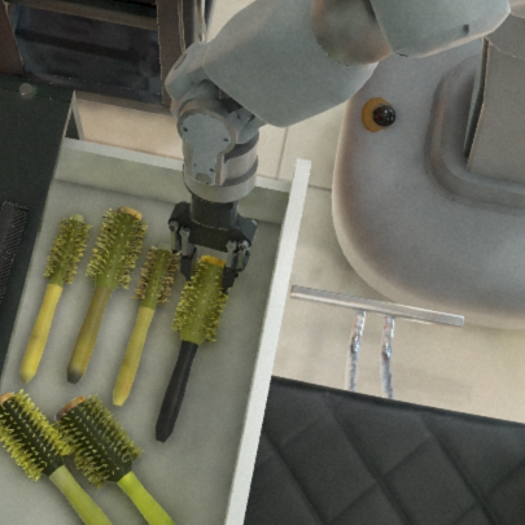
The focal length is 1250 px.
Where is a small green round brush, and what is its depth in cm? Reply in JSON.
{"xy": [75, 222], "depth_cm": 143.5}
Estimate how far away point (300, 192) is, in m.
1.324
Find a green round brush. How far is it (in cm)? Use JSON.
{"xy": [209, 293], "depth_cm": 139.6}
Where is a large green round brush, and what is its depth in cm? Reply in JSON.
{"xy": [112, 462], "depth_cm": 134.2}
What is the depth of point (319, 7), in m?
0.935
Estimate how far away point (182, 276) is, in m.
1.449
